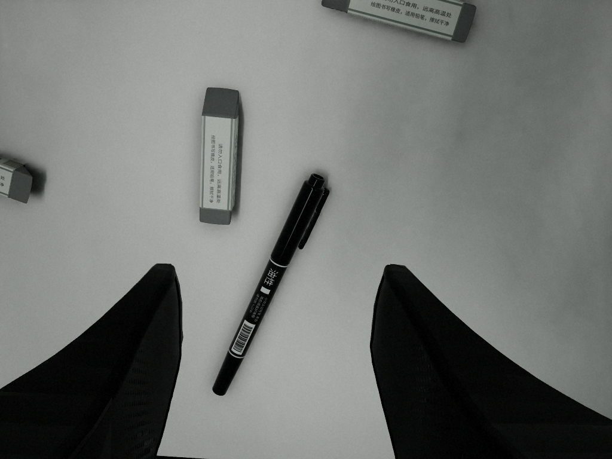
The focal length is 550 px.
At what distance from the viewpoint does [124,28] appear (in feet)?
0.827

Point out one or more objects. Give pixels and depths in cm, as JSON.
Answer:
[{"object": "black pen", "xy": [273, 268], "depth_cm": 28.2}]

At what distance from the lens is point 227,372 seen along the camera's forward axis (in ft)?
1.011

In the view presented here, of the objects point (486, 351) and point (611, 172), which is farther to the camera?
point (611, 172)

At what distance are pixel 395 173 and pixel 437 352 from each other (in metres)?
0.196

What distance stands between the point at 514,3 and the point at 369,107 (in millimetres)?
77

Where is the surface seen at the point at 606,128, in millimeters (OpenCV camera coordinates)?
(143, -48, 261)

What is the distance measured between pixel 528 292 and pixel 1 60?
28.8cm

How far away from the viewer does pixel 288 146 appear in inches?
10.62

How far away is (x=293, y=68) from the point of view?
0.840 feet

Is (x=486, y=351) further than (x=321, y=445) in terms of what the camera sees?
No

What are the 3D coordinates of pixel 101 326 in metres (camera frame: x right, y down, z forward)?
(-0.033, 0.016, 0.090)

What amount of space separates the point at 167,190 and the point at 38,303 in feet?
0.339

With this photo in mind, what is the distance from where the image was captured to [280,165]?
273mm

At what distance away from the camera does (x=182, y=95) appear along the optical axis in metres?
0.262

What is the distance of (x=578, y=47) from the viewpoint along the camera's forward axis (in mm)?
248

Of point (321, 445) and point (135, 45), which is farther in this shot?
point (321, 445)

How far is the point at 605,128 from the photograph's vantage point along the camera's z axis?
0.857 ft
